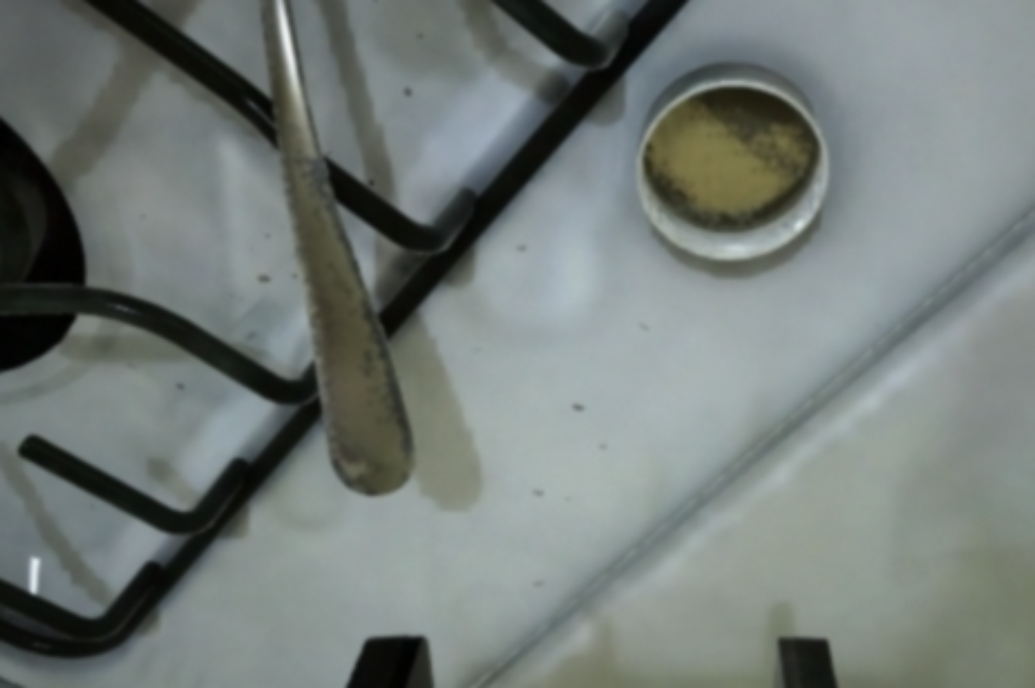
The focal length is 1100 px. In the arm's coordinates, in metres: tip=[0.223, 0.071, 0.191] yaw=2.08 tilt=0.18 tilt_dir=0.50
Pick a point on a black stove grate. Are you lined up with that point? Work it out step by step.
Black stove grate: pixel (604, 41)
Spot straight below the gripper: (640, 191)
Gap right in the picture: about -0.005 m
Gap up in the picture: about 0.042 m
Picture right, in the arm's axes = (cos(yaw), sin(yaw)) = (cos(2.08), sin(2.08)) = (-0.487, 0.873)
Picture up, in the arm's axes = (-sin(yaw), cos(yaw)) = (-0.873, -0.487)
Move = gap right * picture right + gap up * picture up = -0.005 * (-0.487, 0.873) + 0.042 * (-0.873, -0.487) = (-0.034, -0.025) m
New position = tip + move = (0.223, 0.071) + (-0.034, -0.025) = (0.189, 0.046) m
Length of the move = sqrt((-0.034)^2 + (-0.025)^2) = 0.042 m
Lined up (within 0.02 m)? 0.042 >= 0.02, so no
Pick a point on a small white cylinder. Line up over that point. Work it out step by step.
Small white cylinder: pixel (743, 123)
Spot straight below the gripper: (640, 191)
Gap right in the picture: about 0.025 m
Gap up in the picture: about 0.017 m
Picture right, in the arm's axes = (cos(yaw), sin(yaw)) = (cos(2.08), sin(2.08)) = (-0.487, 0.873)
Picture up, in the arm's axes = (-sin(yaw), cos(yaw)) = (-0.873, -0.487)
Move = gap right * picture right + gap up * picture up = 0.025 * (-0.487, 0.873) + 0.017 * (-0.873, -0.487) = (-0.027, 0.014) m
New position = tip + move = (0.223, 0.071) + (-0.027, 0.014) = (0.196, 0.085) m
Length of the move = sqrt((-0.027)^2 + 0.014^2) = 0.030 m
Lined up before the move (within 0.02 m)? 0.030 >= 0.02, so no
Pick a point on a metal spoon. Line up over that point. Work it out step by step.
Metal spoon: pixel (365, 465)
Spot straight below the gripper: (640, 191)
Gap right in the picture: about -0.061 m
Gap up in the picture: about -0.042 m
Picture right, in the arm's axes = (cos(yaw), sin(yaw)) = (cos(2.08), sin(2.08)) = (-0.487, 0.873)
Picture up, in the arm's axes = (-sin(yaw), cos(yaw)) = (-0.873, -0.487)
Move = gap right * picture right + gap up * picture up = -0.061 * (-0.487, 0.873) + (-0.042) * (-0.873, -0.487) = (0.066, -0.033) m
New position = tip + move = (0.223, 0.071) + (0.066, -0.033) = (0.289, 0.038) m
Length of the move = sqrt(0.066^2 + (-0.033)^2) = 0.074 m
Lined up before the move (within 0.02 m)? 0.074 >= 0.02, so no
